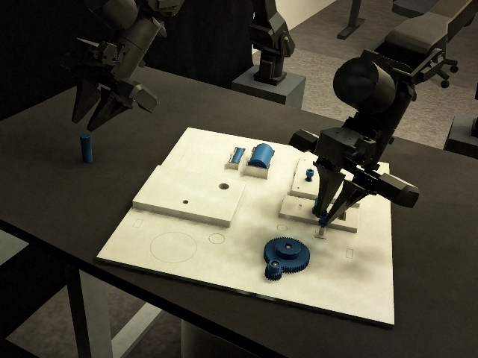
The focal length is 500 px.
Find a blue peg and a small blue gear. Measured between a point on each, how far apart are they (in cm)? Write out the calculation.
Blue peg: at (87, 146), depth ≈ 83.0 cm
Small blue gear: at (273, 271), depth ≈ 63.5 cm
Gap across the image ≈ 34.3 cm
Depth gap = 83.0 - 63.5 = 19.5 cm
Distance = √(gap across the image² + depth gap²) = √(34.3² + 19.5²) = 39.5 cm
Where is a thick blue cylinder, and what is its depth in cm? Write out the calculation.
Location: (261, 159)
Opposite edges: (253, 152), (271, 160)
Span in the image = √((271 - 253)² + (160 - 152)²) = 20 px
Actual span ≈ 3.3 cm
Depth = focal length · actual span / span in the image = 500 · 3.3 / 20 = 82.5 cm
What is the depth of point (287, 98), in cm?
116.3
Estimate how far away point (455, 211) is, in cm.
81.2
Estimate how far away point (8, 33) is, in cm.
162.6
